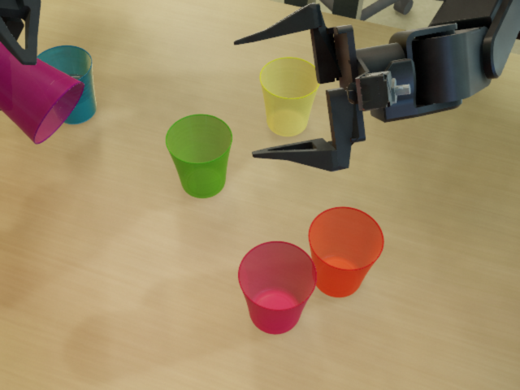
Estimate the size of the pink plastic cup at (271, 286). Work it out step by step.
Real size ≈ 9.3 cm
Opposite edges: (253, 322), (293, 244)
Size in the image = √((293 - 253)² + (322 - 244)²) = 88 px
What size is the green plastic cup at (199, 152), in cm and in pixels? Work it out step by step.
Real size ≈ 10.2 cm
Opposite edges: (199, 113), (199, 198)
Size in the image = 198 - 113 = 85 px
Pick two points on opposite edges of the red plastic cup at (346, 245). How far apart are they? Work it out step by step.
Real size ≈ 9.5 cm
Opposite edges: (341, 206), (354, 292)
Size in the image = √((354 - 341)² + (292 - 206)²) = 87 px
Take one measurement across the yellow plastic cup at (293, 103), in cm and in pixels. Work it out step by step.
Real size ≈ 10.1 cm
Opposite edges: (285, 56), (298, 133)
Size in the image = √((298 - 285)² + (133 - 56)²) = 78 px
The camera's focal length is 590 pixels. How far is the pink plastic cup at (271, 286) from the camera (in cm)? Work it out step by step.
Depth = focal length × real size / size in the image = 590 × 9.3 / 88 = 62.4 cm
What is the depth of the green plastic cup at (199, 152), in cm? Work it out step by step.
Depth = focal length × real size / size in the image = 590 × 10.2 / 85 = 70.8 cm
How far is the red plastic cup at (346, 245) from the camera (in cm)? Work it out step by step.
Depth = focal length × real size / size in the image = 590 × 9.5 / 87 = 64.4 cm
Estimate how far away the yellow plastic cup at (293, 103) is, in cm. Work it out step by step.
Depth = focal length × real size / size in the image = 590 × 10.1 / 78 = 76.4 cm
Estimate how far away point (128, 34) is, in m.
0.920
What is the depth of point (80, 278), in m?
0.665
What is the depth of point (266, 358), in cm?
61.2
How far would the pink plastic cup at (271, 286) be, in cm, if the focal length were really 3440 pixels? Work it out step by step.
Depth = focal length × real size / size in the image = 3440 × 9.3 / 88 = 363.5 cm
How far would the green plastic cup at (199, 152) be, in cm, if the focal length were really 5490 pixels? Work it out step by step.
Depth = focal length × real size / size in the image = 5490 × 10.2 / 85 = 658.8 cm
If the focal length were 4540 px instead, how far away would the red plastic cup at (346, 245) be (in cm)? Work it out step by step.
Depth = focal length × real size / size in the image = 4540 × 9.5 / 87 = 495.7 cm
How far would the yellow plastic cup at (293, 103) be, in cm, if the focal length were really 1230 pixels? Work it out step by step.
Depth = focal length × real size / size in the image = 1230 × 10.1 / 78 = 159.3 cm
